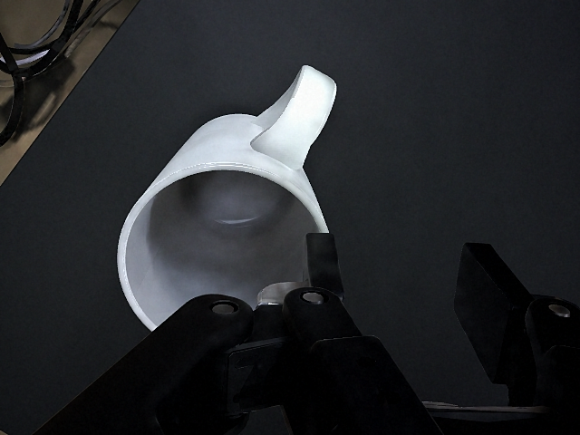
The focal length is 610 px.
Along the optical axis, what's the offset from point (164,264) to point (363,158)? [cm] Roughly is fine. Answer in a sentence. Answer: The distance from the camera to point (363,158) exceeds that to point (164,264) by 7 centimeters.
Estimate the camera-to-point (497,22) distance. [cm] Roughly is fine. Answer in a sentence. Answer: From the lens, point (497,22) is about 33 centimeters away.
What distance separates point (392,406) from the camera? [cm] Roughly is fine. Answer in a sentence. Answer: From the viewpoint of this photo, point (392,406) is 8 centimeters away.
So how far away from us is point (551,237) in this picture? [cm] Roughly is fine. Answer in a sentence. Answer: Seen from the camera, point (551,237) lies at a depth of 37 centimeters.
